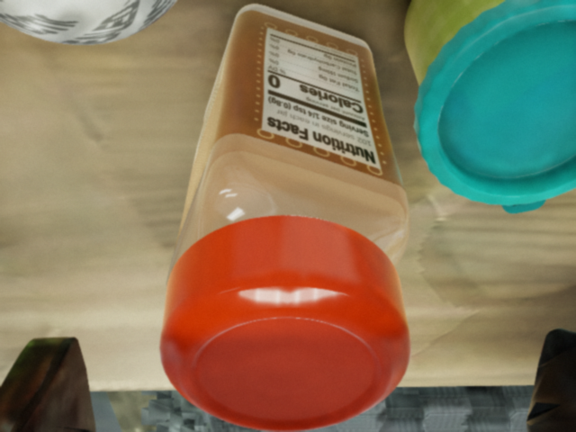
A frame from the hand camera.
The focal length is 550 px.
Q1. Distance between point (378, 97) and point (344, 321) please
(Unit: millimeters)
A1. 75 mm.

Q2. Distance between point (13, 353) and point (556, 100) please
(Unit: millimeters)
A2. 258 mm.

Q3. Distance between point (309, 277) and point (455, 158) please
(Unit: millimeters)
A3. 69 mm.

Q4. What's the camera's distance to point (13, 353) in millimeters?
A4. 267 mm.

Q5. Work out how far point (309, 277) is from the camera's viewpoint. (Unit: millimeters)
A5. 81 mm.

